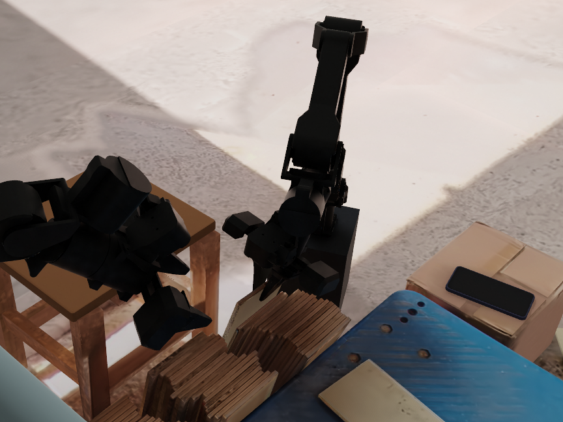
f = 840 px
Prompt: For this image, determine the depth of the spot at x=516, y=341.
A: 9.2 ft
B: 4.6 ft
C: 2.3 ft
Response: B

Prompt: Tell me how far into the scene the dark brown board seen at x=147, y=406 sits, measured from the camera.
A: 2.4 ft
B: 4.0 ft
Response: B

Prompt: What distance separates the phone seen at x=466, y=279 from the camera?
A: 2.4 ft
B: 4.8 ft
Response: B

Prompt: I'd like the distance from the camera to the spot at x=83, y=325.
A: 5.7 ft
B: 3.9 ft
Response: B

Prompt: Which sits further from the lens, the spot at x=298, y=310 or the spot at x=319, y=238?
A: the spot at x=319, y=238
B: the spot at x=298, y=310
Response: A

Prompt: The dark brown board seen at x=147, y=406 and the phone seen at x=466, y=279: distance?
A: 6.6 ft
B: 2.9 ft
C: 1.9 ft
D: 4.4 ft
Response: C

